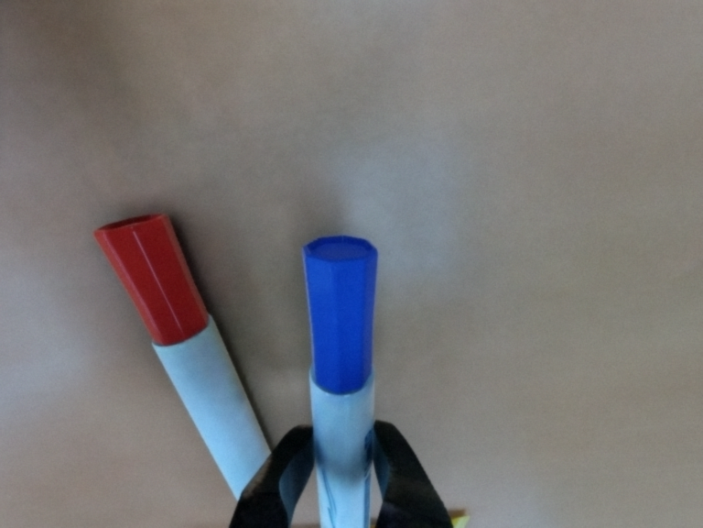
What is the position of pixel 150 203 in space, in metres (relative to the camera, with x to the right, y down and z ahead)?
(-0.057, -0.017, 0.077)

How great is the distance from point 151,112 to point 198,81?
0.014 meters

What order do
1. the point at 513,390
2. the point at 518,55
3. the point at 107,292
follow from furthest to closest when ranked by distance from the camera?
the point at 513,390
the point at 107,292
the point at 518,55

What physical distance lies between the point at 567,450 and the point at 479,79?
0.168m

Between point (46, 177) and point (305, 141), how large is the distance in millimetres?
70

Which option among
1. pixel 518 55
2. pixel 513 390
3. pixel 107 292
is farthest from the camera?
pixel 513 390

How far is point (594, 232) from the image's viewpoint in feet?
0.281

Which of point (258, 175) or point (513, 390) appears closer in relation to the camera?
point (258, 175)

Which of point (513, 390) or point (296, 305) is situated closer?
point (296, 305)

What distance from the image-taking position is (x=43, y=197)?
0.246 feet

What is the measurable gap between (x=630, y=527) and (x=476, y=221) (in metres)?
0.238

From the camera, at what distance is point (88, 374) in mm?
102

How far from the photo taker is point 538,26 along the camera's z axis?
6.4 cm

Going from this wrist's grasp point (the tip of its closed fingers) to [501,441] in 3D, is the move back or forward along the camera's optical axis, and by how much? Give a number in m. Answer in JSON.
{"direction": "forward", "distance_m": 0.041}

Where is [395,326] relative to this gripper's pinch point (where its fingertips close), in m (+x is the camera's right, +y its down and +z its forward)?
(0.012, -0.030, 0.011)

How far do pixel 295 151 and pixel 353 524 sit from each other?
0.114 meters

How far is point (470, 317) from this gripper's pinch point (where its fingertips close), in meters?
0.052

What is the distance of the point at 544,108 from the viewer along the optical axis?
7.1 cm

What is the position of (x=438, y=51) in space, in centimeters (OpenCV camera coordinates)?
(2.1, -5.0, 6.5)

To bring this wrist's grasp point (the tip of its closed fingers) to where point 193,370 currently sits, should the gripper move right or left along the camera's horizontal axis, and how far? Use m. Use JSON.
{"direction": "left", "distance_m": 0.051}

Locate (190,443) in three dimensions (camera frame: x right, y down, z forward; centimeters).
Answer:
(-7.1, 7.9, 12.0)

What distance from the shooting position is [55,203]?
0.076 metres

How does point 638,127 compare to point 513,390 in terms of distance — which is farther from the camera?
point 513,390

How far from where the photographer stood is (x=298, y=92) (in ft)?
0.220

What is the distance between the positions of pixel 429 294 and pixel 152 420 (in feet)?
0.406

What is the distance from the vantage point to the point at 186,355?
0.079 m

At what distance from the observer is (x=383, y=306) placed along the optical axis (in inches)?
3.71
